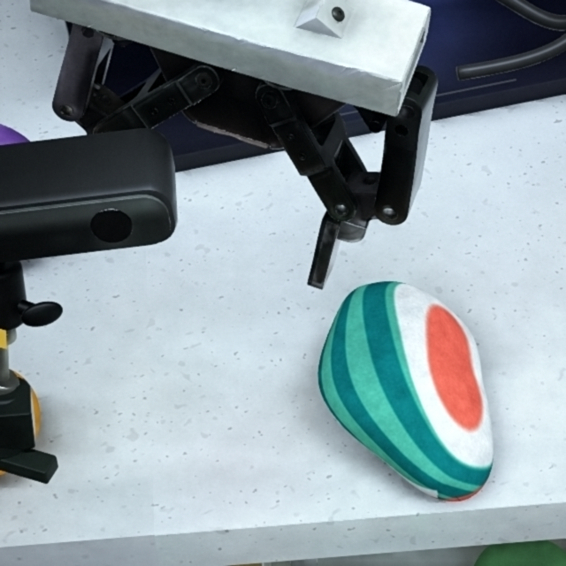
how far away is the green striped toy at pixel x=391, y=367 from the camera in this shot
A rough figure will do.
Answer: 105 centimetres.
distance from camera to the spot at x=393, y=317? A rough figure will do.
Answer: 106 centimetres.
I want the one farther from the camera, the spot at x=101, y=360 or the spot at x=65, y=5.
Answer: The spot at x=101, y=360.
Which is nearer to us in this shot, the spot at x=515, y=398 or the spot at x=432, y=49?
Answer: The spot at x=515, y=398.
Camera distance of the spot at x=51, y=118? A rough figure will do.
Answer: 126 centimetres.
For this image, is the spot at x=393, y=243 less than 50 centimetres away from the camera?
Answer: No.
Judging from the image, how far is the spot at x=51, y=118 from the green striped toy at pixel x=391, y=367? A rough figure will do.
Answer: 31 centimetres.
